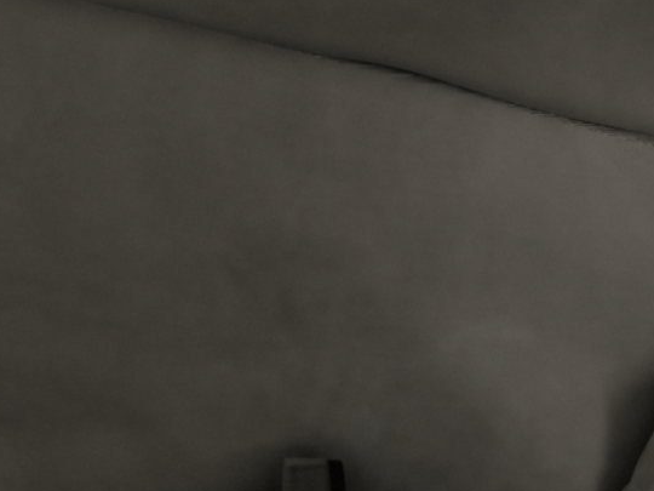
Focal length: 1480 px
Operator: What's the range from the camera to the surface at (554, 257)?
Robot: 0.154 m
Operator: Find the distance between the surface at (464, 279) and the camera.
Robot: 0.157 m
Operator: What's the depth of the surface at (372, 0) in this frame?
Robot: 0.142 m
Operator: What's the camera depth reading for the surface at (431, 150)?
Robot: 0.154 m
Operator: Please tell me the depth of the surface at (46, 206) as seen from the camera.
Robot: 0.149 m
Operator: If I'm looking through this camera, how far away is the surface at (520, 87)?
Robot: 0.151 m
